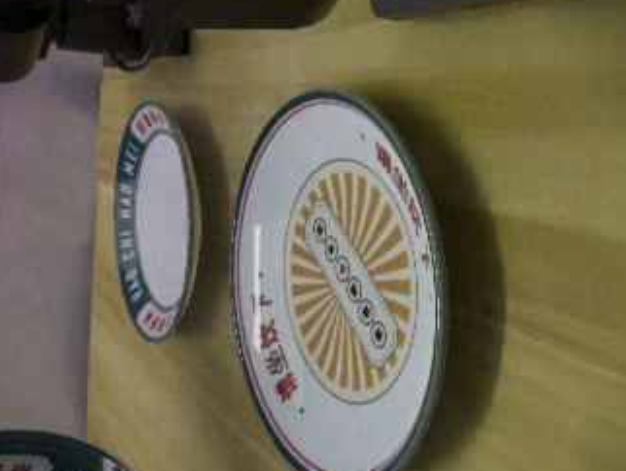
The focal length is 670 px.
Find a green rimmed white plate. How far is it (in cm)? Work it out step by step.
Location: (166, 220)
Endpoints: (157, 101), (157, 344)
Size in pixels = 344 - 101 = 243 px
Physical size ≈ 18.1 cm
Depth = focal length × physical size / size in pixels = 670 × 18.1 / 243 = 49.9 cm
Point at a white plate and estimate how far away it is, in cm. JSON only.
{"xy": [313, 211], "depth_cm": 35.6}
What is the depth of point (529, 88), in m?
0.25
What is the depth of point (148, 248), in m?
0.57
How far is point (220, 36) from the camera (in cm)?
47.9
